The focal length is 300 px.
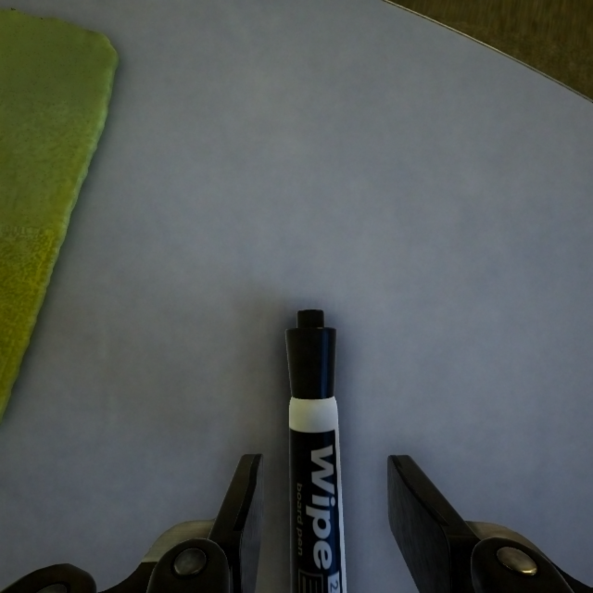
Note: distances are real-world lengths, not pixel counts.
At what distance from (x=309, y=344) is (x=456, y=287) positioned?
6.9cm

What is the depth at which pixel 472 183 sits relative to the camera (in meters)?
0.131

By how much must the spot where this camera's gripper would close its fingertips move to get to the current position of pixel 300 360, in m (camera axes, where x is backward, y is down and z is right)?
(-0.008, -0.036, -0.008)

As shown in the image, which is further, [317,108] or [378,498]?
[317,108]

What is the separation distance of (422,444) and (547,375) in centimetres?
5.7

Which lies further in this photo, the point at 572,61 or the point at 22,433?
the point at 572,61

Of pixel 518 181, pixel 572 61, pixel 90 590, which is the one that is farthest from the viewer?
pixel 572 61

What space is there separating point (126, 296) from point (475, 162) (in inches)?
6.40

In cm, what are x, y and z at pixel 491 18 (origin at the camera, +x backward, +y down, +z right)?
(-102.0, -95.6, 67.2)

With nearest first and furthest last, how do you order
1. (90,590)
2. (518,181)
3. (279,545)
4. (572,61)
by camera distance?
(90,590)
(279,545)
(518,181)
(572,61)

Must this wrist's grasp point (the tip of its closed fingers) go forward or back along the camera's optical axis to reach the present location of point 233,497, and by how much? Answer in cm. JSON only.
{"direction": "back", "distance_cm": 2.4}

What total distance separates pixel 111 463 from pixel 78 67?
0.572ft

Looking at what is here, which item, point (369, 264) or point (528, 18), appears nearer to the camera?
point (369, 264)

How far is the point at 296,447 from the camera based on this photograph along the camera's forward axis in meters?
0.097

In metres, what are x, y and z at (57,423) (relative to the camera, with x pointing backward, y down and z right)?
(-0.114, 0.049, -0.092)

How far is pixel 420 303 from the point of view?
0.122 m

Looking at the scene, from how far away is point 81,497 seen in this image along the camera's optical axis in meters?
0.110

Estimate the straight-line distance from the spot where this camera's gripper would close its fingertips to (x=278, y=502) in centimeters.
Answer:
3.0

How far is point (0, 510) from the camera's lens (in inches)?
4.29

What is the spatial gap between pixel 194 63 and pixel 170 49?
1.4cm

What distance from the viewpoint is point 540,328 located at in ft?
0.393

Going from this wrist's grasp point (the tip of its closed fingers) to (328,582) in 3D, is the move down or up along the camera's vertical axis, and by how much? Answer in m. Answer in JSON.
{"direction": "down", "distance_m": 0.028}

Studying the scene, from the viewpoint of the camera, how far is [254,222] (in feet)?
0.420

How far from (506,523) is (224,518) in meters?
0.109

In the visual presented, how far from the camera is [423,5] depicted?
103.1cm

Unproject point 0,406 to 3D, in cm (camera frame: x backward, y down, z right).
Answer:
(-11.2, 4.2, -11.2)

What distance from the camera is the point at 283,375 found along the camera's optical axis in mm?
117
